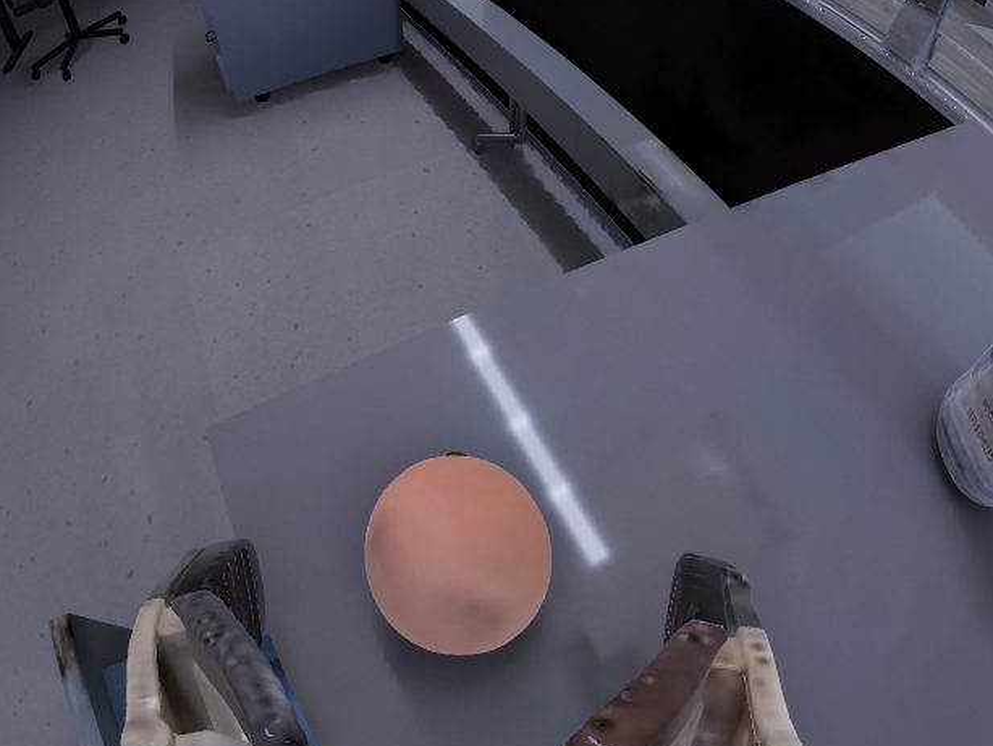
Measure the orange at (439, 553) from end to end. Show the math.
Actual span ≈ 5.0 cm
Endpoints: (365, 553), (551, 553)
Span in the image = 551 - 365 = 186 px
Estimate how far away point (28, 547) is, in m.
0.978
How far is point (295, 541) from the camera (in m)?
0.192
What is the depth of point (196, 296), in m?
1.358
